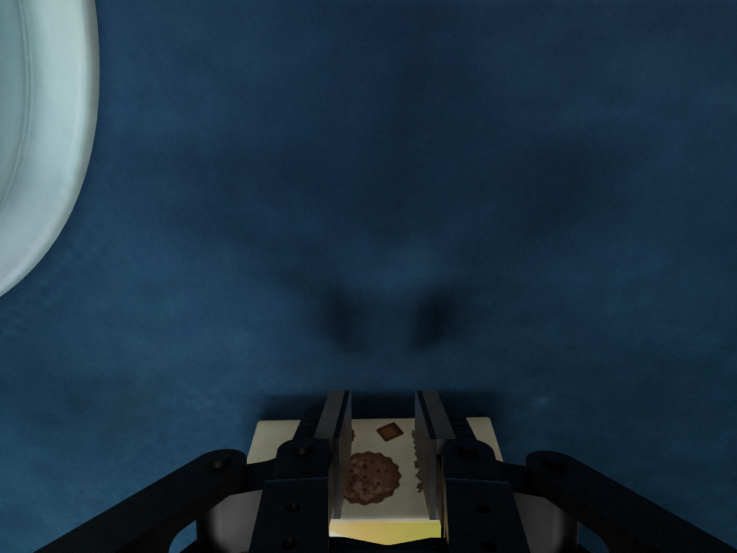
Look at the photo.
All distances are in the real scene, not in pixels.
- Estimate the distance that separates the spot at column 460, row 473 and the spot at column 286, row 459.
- 3.9 cm
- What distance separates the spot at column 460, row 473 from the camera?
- 9.9 cm
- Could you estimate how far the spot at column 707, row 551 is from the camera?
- 7.6 cm
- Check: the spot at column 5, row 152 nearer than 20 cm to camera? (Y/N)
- Y
